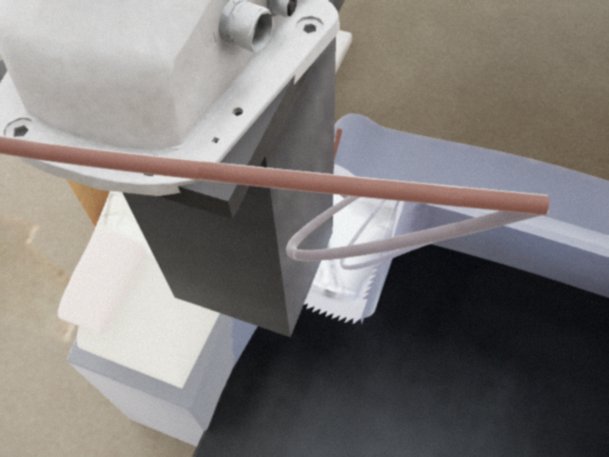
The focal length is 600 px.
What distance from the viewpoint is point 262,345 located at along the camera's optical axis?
858 mm

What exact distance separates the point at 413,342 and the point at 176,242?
0.435m

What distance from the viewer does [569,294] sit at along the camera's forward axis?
884 millimetres

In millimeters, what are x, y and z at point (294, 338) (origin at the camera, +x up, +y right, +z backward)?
(-158, -14, -862)

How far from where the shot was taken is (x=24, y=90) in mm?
310

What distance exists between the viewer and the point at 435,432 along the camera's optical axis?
0.787 m

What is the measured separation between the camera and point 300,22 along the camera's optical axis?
0.364 m

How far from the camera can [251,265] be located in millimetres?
529

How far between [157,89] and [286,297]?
32.2cm

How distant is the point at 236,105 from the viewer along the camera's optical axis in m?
0.328

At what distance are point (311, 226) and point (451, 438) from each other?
0.492 metres

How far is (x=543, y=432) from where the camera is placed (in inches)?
30.81

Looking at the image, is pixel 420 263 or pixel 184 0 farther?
pixel 420 263

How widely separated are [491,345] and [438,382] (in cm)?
9.6

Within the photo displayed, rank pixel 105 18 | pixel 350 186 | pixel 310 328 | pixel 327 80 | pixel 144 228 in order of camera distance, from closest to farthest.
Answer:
pixel 350 186
pixel 105 18
pixel 327 80
pixel 144 228
pixel 310 328

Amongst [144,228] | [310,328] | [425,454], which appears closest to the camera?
[144,228]

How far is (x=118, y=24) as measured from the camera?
271 mm

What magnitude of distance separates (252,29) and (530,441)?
0.690 m

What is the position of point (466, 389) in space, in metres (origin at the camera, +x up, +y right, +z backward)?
(-0.219, 0.220, -0.815)

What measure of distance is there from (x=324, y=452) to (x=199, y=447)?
0.163 metres

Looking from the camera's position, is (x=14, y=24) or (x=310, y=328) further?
(x=310, y=328)

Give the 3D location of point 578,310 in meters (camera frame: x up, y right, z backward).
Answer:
(-0.119, 0.397, -0.871)
